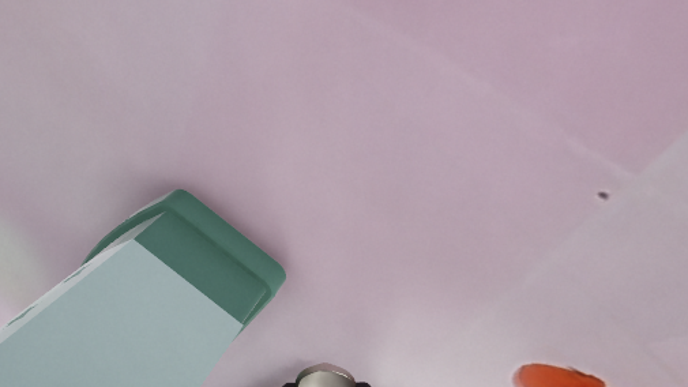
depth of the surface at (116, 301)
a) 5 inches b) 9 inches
a
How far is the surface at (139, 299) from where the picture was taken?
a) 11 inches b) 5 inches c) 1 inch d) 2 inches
b
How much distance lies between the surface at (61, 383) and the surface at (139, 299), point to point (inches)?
1 inch
